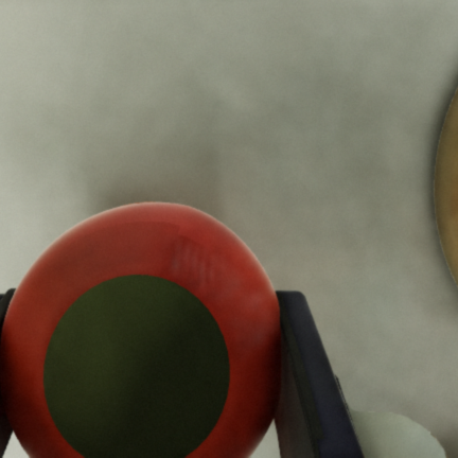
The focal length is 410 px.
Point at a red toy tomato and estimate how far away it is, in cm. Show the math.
Pixel: (152, 353)
Opposite edges: (2, 330), (279, 330)
Apparent size = 279 − 2 = 277 px
Actual size ≈ 4.9 cm
Distance = focal length × actual size / apparent size = 410 × 4.9 / 277 = 7.3 cm
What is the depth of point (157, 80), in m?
0.150
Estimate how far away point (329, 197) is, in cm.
15.4
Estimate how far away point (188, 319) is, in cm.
6.8
